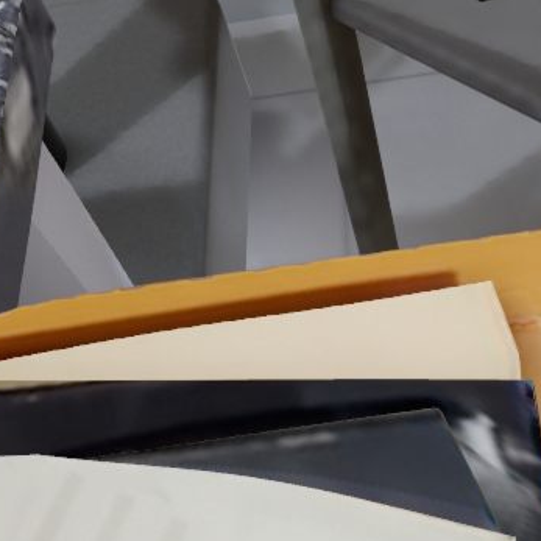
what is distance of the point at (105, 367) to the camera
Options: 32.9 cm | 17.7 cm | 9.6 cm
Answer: 32.9 cm
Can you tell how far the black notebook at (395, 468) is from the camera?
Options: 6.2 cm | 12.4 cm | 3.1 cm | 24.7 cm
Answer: 24.7 cm
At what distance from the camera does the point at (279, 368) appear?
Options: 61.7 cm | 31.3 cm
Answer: 31.3 cm
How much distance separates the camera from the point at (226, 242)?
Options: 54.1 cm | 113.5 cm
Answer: 113.5 cm
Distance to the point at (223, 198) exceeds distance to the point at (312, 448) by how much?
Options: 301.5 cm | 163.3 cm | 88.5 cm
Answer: 88.5 cm
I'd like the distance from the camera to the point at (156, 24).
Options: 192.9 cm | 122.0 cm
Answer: 122.0 cm
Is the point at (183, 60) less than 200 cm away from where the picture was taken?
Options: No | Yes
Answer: Yes
